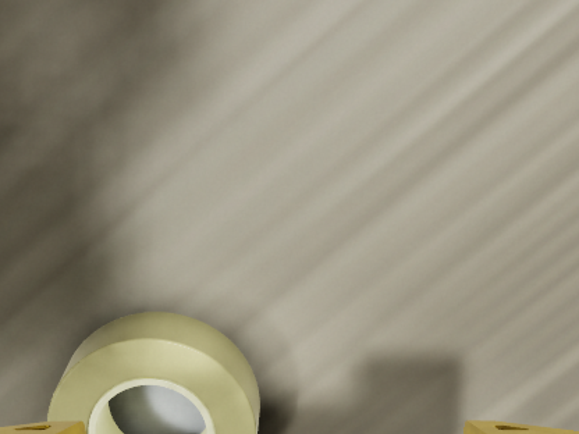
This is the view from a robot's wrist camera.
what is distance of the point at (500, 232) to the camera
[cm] Looks like 28.1 cm.
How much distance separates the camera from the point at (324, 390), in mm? Close to 296 mm.
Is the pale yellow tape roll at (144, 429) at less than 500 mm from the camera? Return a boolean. true
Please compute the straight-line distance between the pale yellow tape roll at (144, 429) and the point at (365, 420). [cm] 6.2 cm or so.
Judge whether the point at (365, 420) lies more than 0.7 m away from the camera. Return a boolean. false
